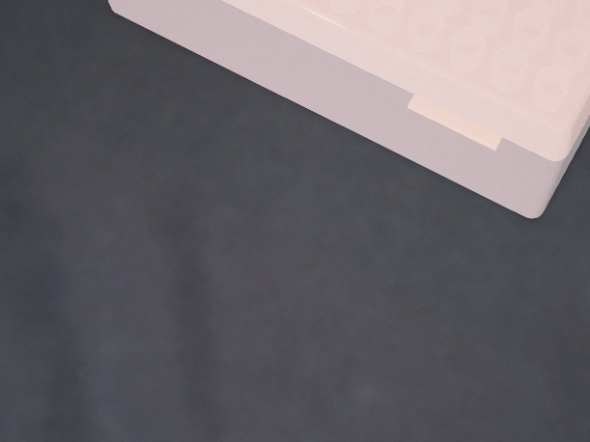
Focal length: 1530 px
How far from the camera would you say the point at (493, 228) is? (in mm) Format: JSON

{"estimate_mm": 337}

What's the range from the camera to the point at (239, 94)? (in mm) Format: JSON

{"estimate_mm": 351}

how far apart the point at (470, 274) and the point at (239, 94)
(in mm) Format: JSON

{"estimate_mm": 67}

Along the viewing direction, how far away is the point at (37, 73)? (in mm) Format: JSON

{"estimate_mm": 355}

What distance separates the point at (470, 274) from the camera? (in mm) Format: JSON

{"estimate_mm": 334}

How far is the point at (493, 228) away from the point at (512, 423)? (in mm) Format: JSON

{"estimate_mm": 43}

